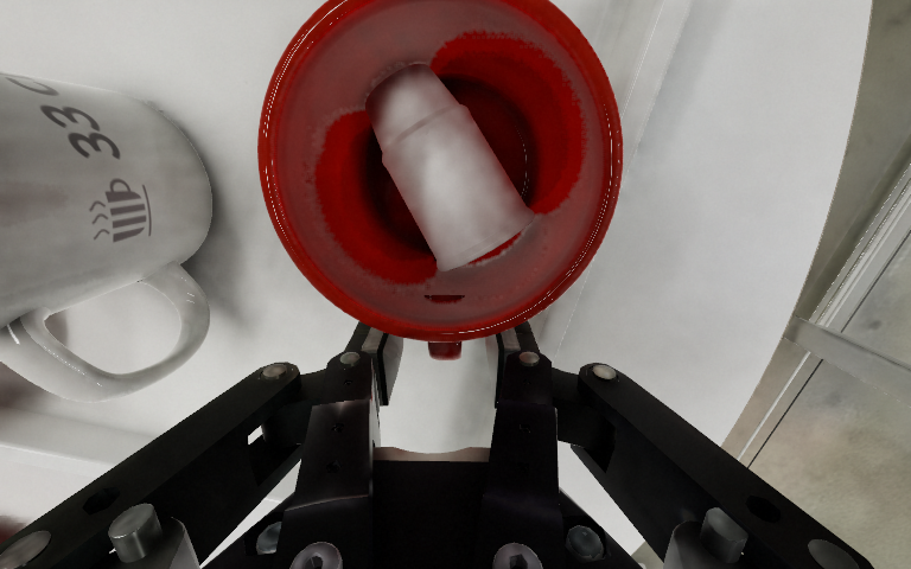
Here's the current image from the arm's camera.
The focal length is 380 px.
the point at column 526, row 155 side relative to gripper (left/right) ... right
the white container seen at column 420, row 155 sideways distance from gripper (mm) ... left by 8
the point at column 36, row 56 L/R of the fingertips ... left
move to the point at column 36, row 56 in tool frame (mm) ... left by 173, up by 98 and forward by 54
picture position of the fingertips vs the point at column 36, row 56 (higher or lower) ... lower
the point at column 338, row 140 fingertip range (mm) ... 77
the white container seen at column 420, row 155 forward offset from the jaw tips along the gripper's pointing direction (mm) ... 6
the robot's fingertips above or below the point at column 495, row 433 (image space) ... above
